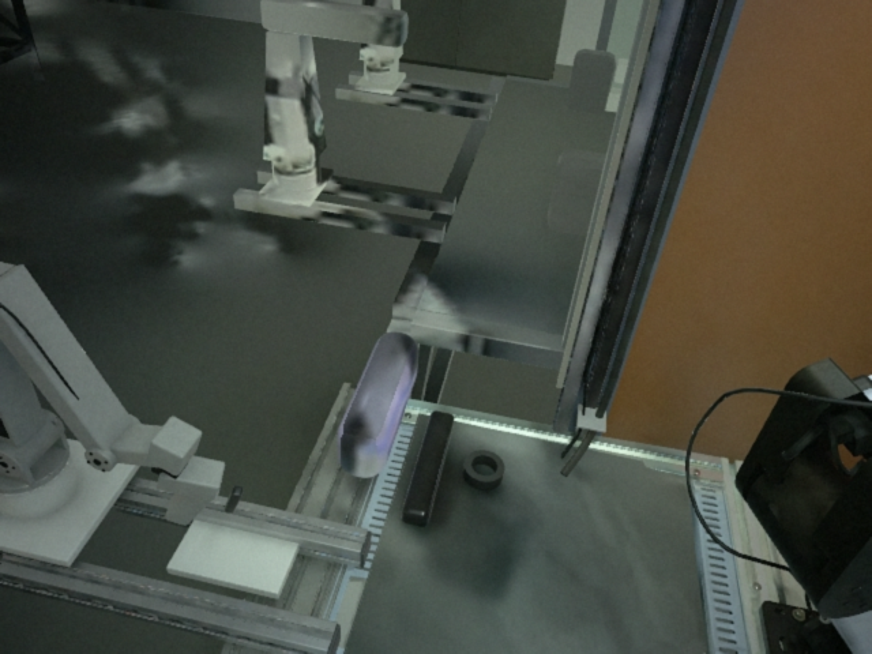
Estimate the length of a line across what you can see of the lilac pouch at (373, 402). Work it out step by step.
True span ≈ 6.7 cm
Opposite edges: (352, 395), (403, 413)
Span in the image = sqrt((403 - 352)^2 + (413 - 395)^2) = 54 px
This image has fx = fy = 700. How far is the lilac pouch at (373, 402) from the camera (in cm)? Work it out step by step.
Depth = focal length * true span / span in the image = 700 * 6.7 / 54 = 86.9 cm
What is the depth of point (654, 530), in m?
0.816
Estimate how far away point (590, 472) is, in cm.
87.7
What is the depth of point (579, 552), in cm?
78.3
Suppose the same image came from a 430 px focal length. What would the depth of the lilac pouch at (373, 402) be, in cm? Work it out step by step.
Depth = focal length * true span / span in the image = 430 * 6.7 / 54 = 53.4 cm
